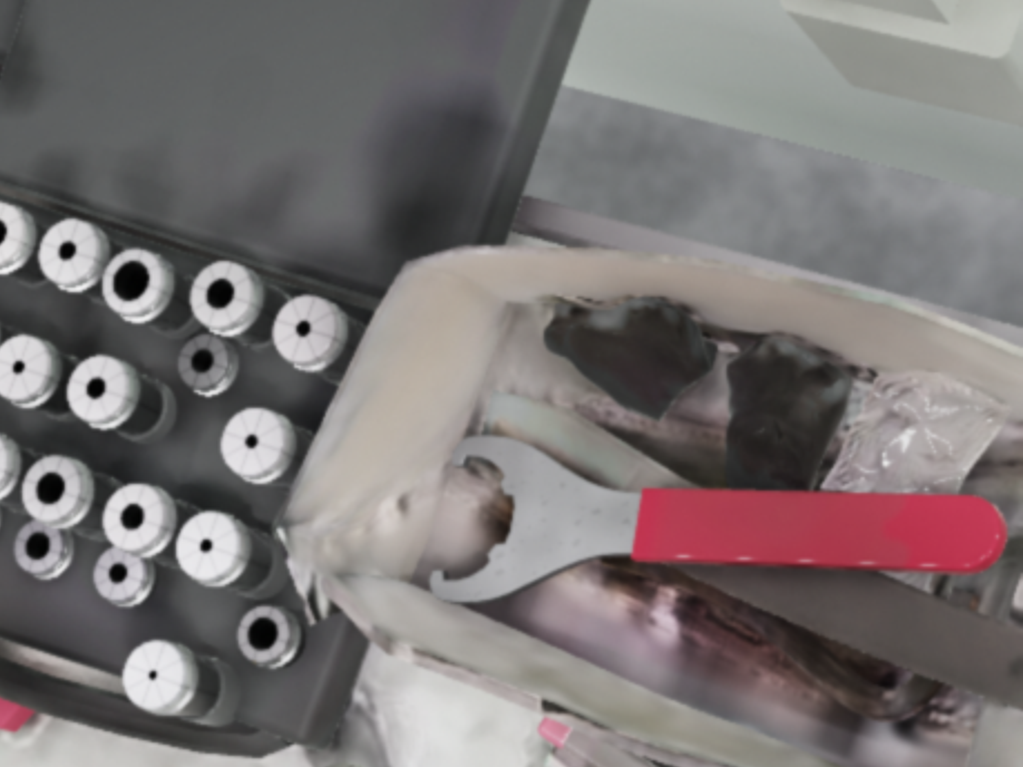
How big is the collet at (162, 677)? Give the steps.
Physical span ≈ 4.1 cm
Opposite edges: (122, 677), (218, 677)
Span in the image = 218 - 122 = 96 px
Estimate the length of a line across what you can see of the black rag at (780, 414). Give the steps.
Physical span ≈ 4.3 cm
Opposite edges: (728, 413), (842, 417)
Span in the image = √((842 - 728)² + (417 - 413)²) = 114 px
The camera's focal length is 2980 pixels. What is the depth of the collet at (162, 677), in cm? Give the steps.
Depth = focal length × physical span / span in the image = 2980 × 4.1 / 96 = 127.3 cm
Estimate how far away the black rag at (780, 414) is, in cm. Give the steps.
Depth = focal length × physical span / span in the image = 2980 × 4.3 / 114 = 112.4 cm
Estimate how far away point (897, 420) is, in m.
1.144
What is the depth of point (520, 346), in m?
1.246
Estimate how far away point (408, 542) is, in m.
1.242
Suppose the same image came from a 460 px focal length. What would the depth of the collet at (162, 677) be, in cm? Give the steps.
Depth = focal length × physical span / span in the image = 460 × 4.1 / 96 = 19.6 cm
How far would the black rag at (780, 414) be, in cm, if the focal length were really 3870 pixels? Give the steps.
Depth = focal length × physical span / span in the image = 3870 × 4.3 / 114 = 146.0 cm
